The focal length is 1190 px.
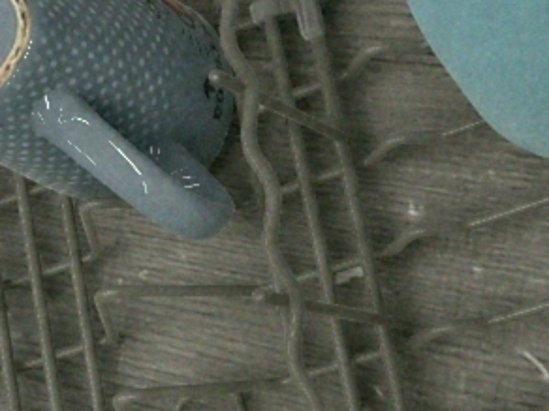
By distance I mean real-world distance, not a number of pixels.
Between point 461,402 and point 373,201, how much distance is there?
0.222ft

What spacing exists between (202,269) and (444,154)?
0.088 m

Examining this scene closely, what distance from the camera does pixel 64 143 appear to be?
326 mm

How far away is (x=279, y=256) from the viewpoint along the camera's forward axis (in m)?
0.300

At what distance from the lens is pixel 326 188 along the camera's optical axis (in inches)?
14.68

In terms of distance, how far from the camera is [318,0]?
1.241ft

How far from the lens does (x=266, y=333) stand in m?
0.373

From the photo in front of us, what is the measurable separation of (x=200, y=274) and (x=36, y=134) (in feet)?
0.268

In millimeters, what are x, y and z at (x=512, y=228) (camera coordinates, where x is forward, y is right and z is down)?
(342, 69, 6)

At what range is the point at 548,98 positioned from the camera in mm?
276

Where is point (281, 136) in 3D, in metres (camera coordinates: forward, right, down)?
(0.384, 0.002, -0.022)

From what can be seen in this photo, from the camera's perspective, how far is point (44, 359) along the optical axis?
15.62 inches

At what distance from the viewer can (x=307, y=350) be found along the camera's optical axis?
0.365 metres

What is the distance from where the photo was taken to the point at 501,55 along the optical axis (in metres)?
0.261

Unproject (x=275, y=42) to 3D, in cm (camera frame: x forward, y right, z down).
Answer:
(38.0, 0.1, -5.1)
